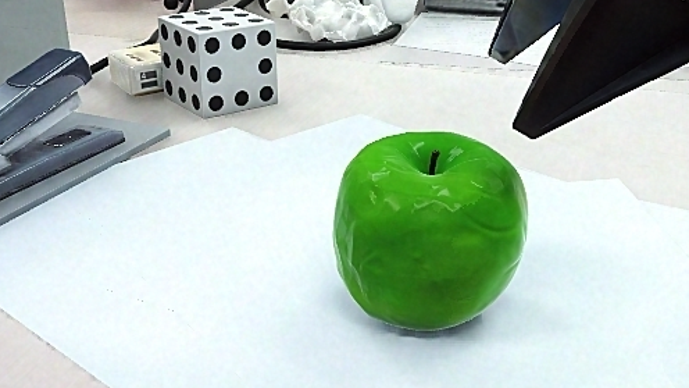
**Question:** which one is more distant the white dotted cube at column 242, row 42 or the green apple at column 464, row 248
**Answer:** The more distant is the white dotted cube.

**Question:** Looking at this photo, what's the depth of point column 372, row 213?
**Answer:** It's roughly 13.3 inches from the lens.

**Question:** What depth would a depth sensor at the camera report for point column 668, row 351?
**Answer:** It's roughly 13.9 inches from the lens.

